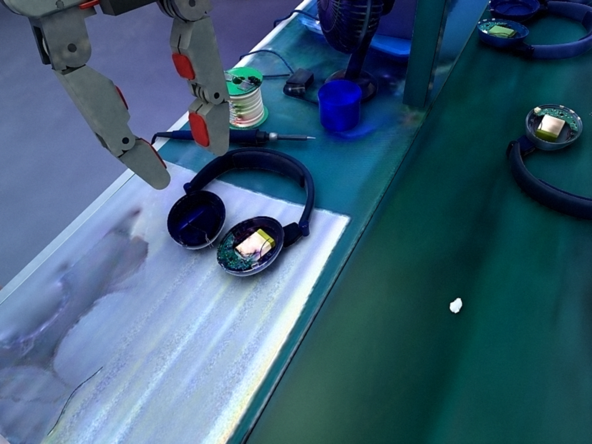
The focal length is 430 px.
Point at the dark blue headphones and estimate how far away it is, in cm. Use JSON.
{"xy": [201, 209], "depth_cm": 53.0}
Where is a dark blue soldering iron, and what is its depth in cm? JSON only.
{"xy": [244, 137], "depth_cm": 60.1}
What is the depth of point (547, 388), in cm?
38.1
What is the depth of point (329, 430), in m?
0.375
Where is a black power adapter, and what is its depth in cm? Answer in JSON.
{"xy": [297, 88], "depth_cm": 66.9}
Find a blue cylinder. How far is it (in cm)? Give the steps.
Position in the image: (336, 95)
Edge pixels: (339, 79), (339, 131)
Apparent span = 131 − 79 = 52 px
True span ≈ 7.4 cm
Distance from the camera = focal length × true span ÷ apparent span = 430 × 7.4 ÷ 52 = 61.2 cm
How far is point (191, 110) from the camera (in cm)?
41.4
